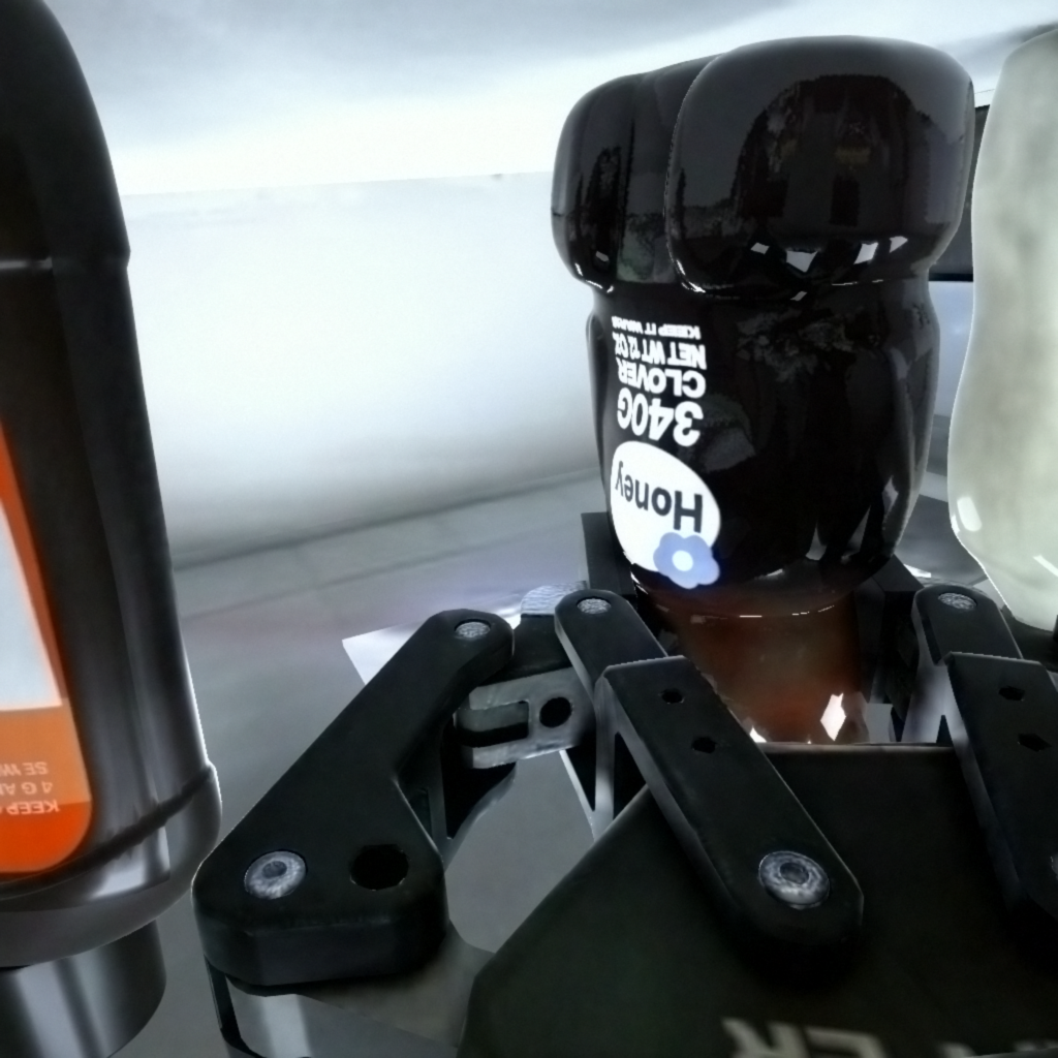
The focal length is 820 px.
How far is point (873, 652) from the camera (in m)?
0.14
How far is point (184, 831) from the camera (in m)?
0.12
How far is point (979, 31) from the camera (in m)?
0.17
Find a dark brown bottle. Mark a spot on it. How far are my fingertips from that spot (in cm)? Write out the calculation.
Where the fingertips would meet: at (712, 551), depth ≈ 17.1 cm
Dark brown bottle: at (797, 282), depth ≈ 10.7 cm
Forward = object depth − fingertip depth = 10.7 − 17.1 = -6.4 cm
Right of the fingertips ≈ -0.3 cm
Down from the fingertips ≈ -3.7 cm
Straight-line distance = √(forward² + right² + down²) = √((-6.4)² + (-0.3)² + (-3.7)²) = 7.4 cm
